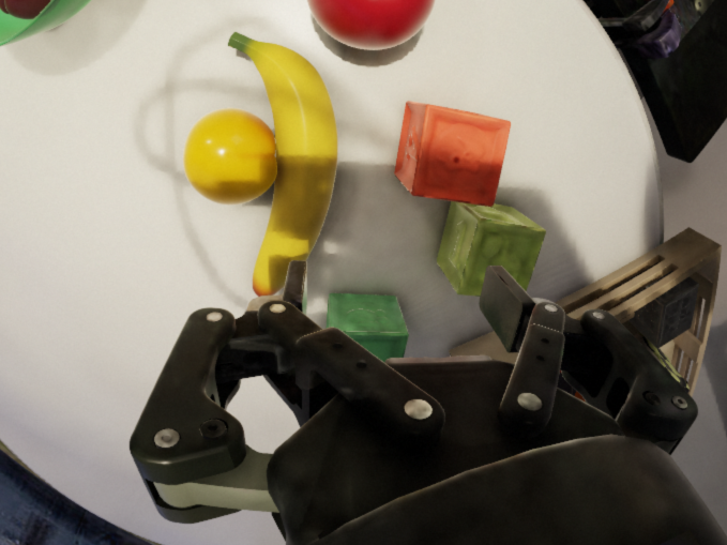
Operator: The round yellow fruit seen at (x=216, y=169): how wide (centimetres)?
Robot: 5.4 cm wide.
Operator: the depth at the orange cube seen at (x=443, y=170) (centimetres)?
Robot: 21.3 cm from the camera.
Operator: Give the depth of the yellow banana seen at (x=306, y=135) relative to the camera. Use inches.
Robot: 8.5 in from the camera.
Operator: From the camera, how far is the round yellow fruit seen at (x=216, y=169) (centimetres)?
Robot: The depth is 21.0 cm.
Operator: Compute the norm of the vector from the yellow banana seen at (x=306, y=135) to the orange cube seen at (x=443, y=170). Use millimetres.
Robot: Somewhere around 82 mm.
